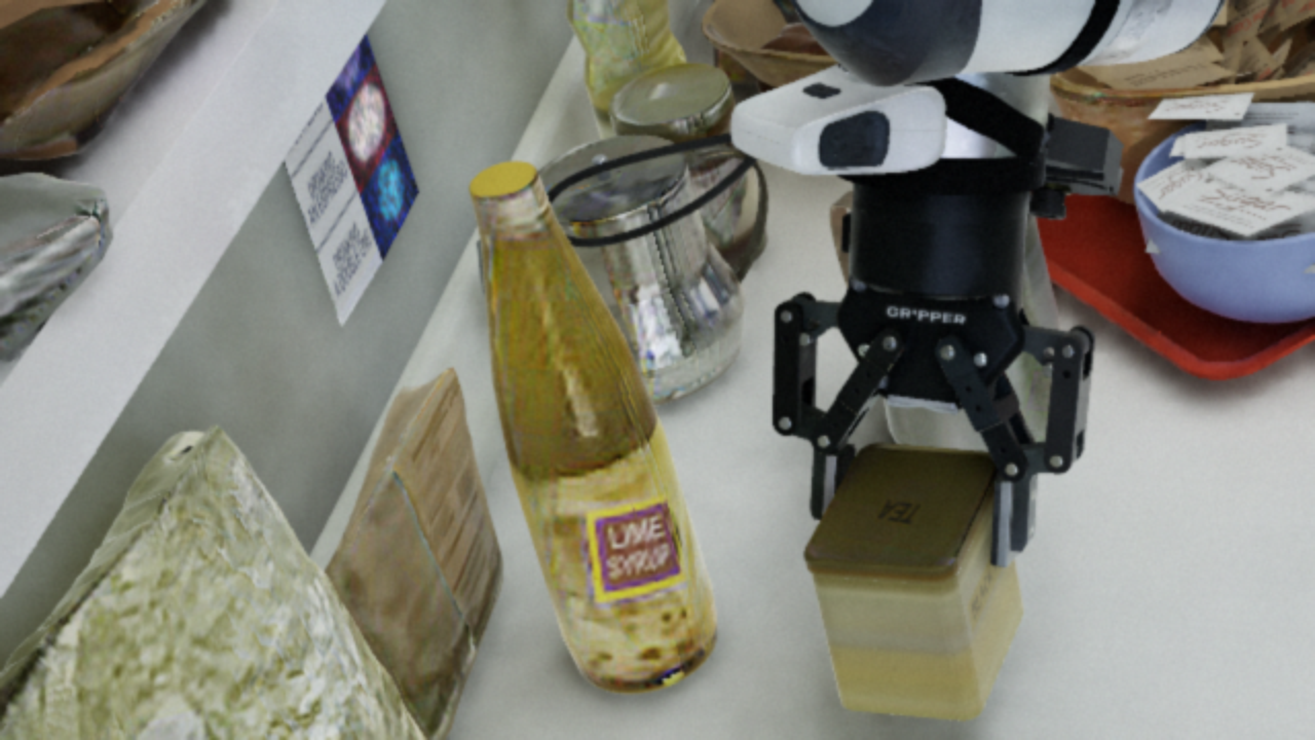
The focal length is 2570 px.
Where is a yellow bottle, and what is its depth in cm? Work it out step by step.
Location: (605, 471)
Edge pixels: (514, 482), (665, 436)
Apparent size = sqrt((665 - 514)^2 + (482 - 436)^2) = 158 px
Actual size: about 7.4 cm
Depth = focal length * actual size / apparent size = 2570 * 7.4 / 158 = 120.4 cm
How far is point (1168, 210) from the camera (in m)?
1.360
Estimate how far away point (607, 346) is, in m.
1.160
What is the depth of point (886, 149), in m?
1.046
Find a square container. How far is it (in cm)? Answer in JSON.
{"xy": [931, 664], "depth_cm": 110.6}
